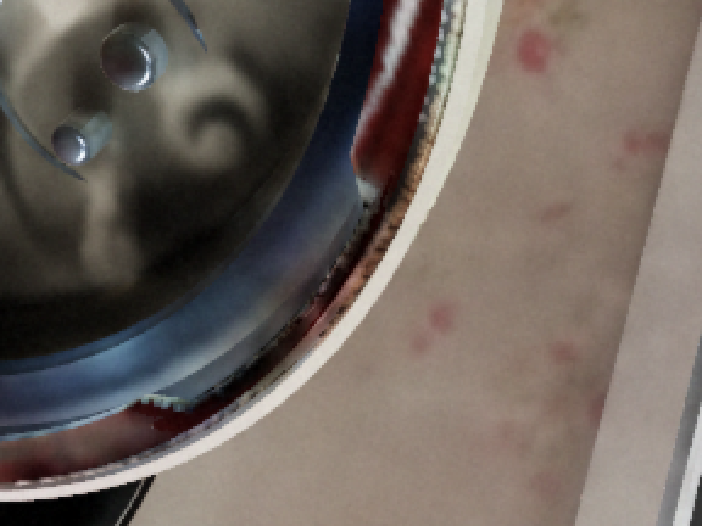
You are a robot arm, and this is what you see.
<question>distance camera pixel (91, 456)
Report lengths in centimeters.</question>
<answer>approx. 22 cm</answer>
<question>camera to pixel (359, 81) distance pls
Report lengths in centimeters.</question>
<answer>approx. 17 cm</answer>
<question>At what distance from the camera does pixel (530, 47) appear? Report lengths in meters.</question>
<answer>approx. 0.67 m</answer>
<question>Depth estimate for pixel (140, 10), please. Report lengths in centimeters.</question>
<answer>approx. 21 cm</answer>
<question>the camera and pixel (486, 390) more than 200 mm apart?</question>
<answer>yes</answer>
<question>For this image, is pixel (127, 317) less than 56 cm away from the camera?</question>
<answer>yes</answer>
